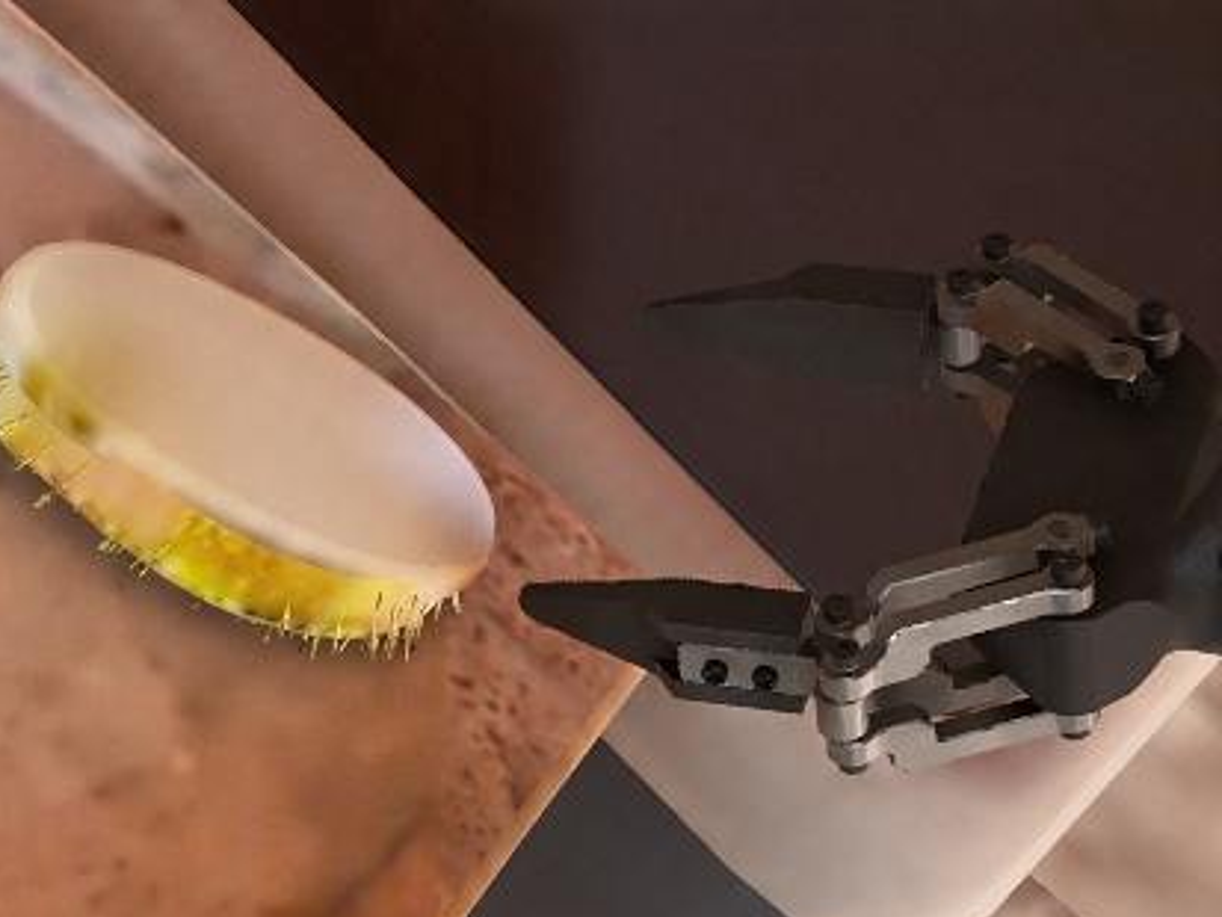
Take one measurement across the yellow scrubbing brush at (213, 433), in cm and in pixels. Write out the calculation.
Physical size: about 6.1 cm
Edge pixels: (136, 564), (284, 316)
Apparent size = sqrt((284 - 136)^2 + (564 - 316)^2) = 289 px
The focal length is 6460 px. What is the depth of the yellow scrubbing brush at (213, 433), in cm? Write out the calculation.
Depth = focal length * physical size / apparent size = 6460 * 6.1 / 289 = 136.4 cm
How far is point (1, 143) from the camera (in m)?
1.379
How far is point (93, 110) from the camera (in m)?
1.396
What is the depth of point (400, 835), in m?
1.315
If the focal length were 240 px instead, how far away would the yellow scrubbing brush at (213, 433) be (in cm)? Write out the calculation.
Depth = focal length * physical size / apparent size = 240 * 6.1 / 289 = 5.1 cm
